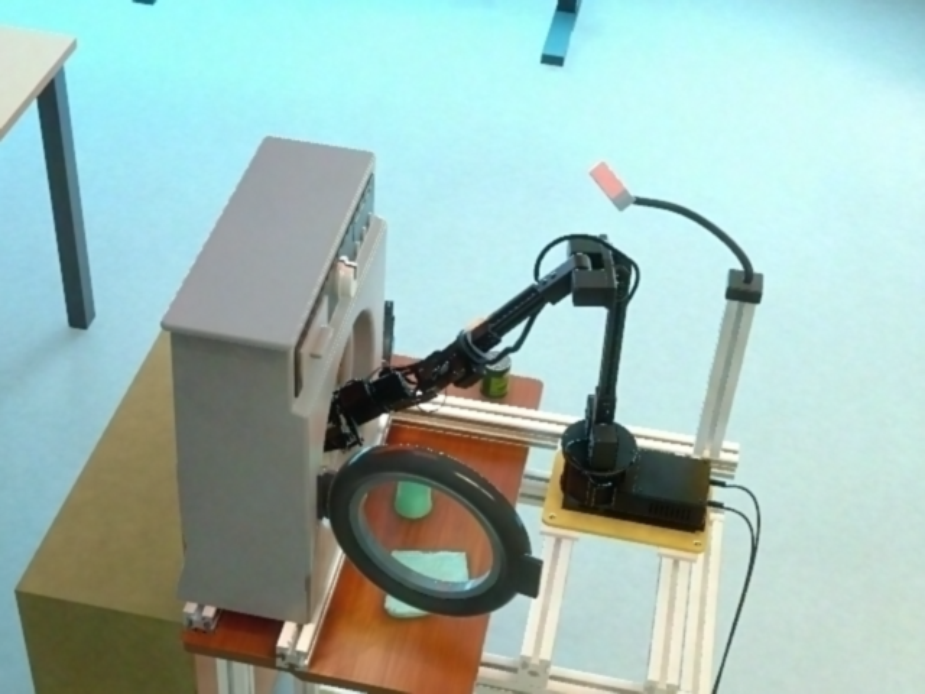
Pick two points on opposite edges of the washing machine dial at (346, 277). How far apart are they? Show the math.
Physical size ≈ 4.0 cm
Edges: (343, 296), (349, 261)
Size in the image = sqrt((349 - 343)^2 + (296 - 261)^2) = 36 px
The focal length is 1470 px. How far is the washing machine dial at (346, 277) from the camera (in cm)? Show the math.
Distance = focal length * physical size / size in the image = 1470 * 4.0 / 36 = 163.3 cm
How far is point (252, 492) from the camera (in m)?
1.660
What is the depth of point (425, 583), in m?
1.731
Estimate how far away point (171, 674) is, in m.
2.101
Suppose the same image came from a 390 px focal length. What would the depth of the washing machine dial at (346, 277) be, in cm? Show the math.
Distance = focal length * physical size / size in the image = 390 * 4.0 / 36 = 43.3 cm
